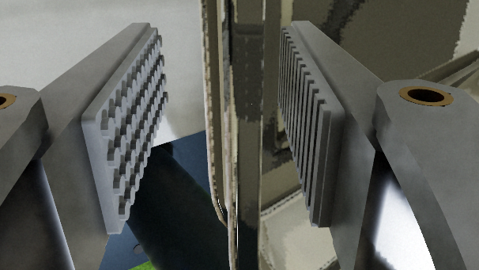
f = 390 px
How far is the spot at (x=186, y=66) from my fingertips, in mm?
76
